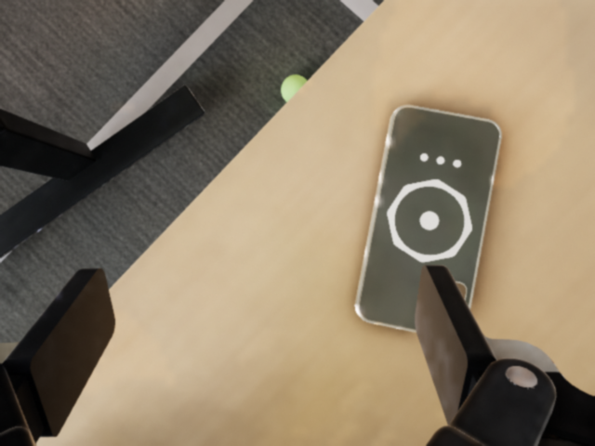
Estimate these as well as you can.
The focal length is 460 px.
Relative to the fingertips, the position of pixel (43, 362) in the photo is lower.
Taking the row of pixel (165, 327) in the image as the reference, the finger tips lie above it.
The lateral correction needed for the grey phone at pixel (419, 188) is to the right.
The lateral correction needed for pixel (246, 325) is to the left.
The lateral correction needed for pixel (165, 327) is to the left.
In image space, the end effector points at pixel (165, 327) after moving down.
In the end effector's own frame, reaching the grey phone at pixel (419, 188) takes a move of 9.1 cm right, 4.0 cm down and 16.5 cm forward.
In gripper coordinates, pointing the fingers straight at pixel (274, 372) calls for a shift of 0.6 cm left and 15.7 cm down.
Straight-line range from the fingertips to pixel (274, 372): 19.6 cm.
